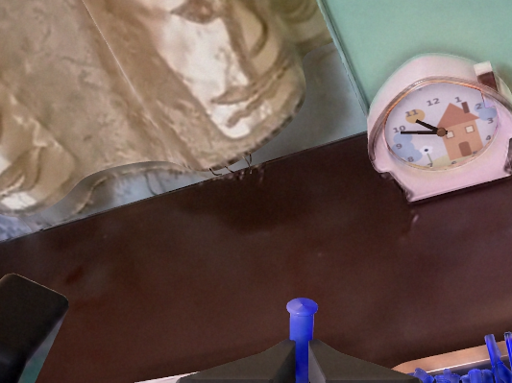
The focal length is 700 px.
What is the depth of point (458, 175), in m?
0.552
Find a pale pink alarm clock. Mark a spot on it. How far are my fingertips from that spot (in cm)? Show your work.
Where the fingertips would meet: at (302, 358), depth ≈ 21.0 cm
Pale pink alarm clock: at (431, 138), depth ≈ 53.3 cm
Ahead = object depth − fingertip depth = 53.3 − 21.0 = 32.3 cm
Right of the fingertips ≈ 9.6 cm
Down from the fingertips ≈ -9.0 cm
Straight-line distance = √(ahead² + right² + down²) = √(32.3² + 9.6² + (-9.0)²) = 34.9 cm
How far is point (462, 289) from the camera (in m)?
0.496
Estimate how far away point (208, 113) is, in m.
0.566
